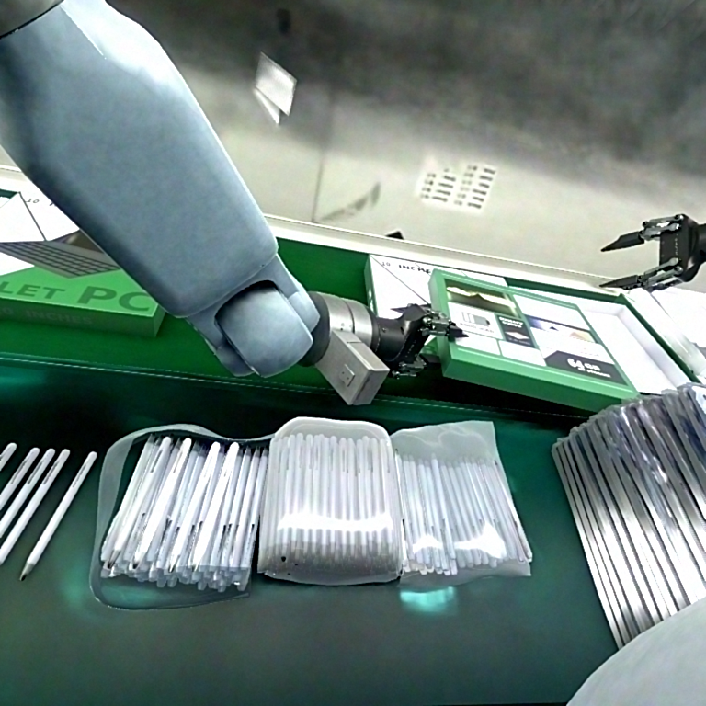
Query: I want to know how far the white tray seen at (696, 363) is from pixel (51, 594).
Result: 93.7 centimetres
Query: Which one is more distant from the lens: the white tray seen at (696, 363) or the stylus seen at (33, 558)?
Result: The white tray
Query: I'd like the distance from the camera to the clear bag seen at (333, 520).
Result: 39.8 centimetres
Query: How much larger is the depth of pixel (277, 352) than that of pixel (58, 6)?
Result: 18.0 centimetres
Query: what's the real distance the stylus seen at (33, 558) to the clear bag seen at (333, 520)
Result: 26.0 centimetres
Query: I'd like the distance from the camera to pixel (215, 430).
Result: 50.4 centimetres
